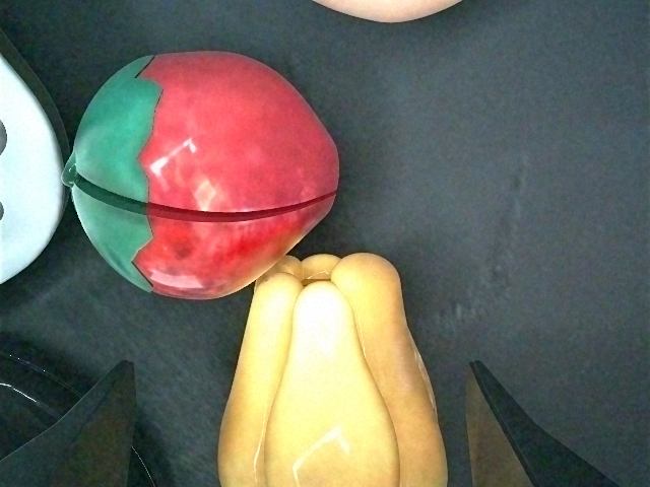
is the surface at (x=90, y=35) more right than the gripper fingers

No.

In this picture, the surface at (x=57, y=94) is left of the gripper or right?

left

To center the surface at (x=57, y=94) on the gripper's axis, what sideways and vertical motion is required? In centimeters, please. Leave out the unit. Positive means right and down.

(-5.5, -6.0)

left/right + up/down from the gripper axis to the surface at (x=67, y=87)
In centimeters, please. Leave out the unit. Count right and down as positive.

(-5.2, -6.2)

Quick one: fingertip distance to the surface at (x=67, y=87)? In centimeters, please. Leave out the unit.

8.4

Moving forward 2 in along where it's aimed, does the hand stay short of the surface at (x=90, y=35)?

No.

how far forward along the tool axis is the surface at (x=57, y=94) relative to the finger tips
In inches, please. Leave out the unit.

0.9

